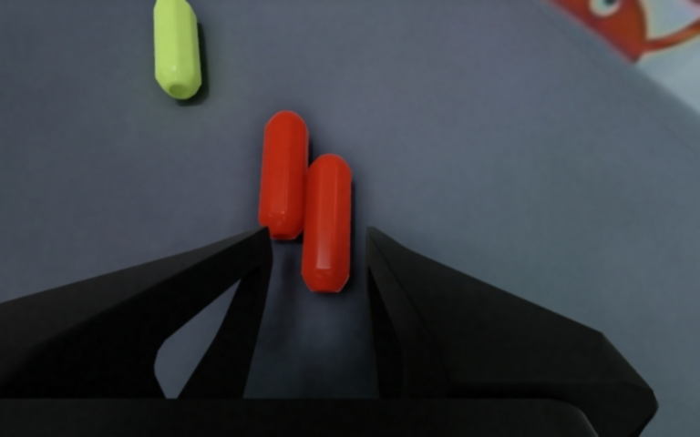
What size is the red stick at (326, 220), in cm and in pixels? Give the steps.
Actual span ~ 5.4 cm
Opposite edges: (325, 292), (327, 154)
Apparent span = sqrt((327 - 325)**2 + (292 - 154)**2) = 138 px
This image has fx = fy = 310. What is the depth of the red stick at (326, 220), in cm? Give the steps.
Depth = focal length * actual span / apparent span = 310 * 5.4 / 138 = 12.1 cm
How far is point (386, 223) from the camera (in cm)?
13.4
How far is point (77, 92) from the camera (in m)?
0.155
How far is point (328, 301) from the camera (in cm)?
12.4
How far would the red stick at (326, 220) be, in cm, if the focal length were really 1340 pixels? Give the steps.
Depth = focal length * actual span / apparent span = 1340 * 5.4 / 138 = 52.4 cm
